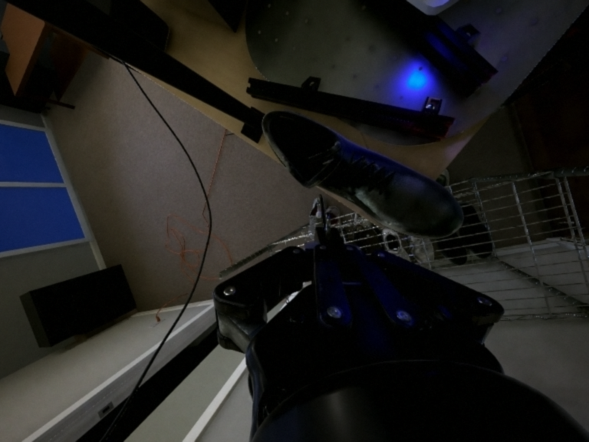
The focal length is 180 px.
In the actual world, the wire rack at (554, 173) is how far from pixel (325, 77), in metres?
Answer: Around 0.635 metres
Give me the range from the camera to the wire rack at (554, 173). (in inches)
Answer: Around 18.1 inches
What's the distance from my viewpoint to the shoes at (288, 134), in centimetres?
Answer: Around 31.3 centimetres
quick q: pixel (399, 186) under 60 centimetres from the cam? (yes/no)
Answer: Yes
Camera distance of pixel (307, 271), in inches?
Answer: Around 4.6 inches
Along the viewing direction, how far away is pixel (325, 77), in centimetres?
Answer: Around 30.6 centimetres
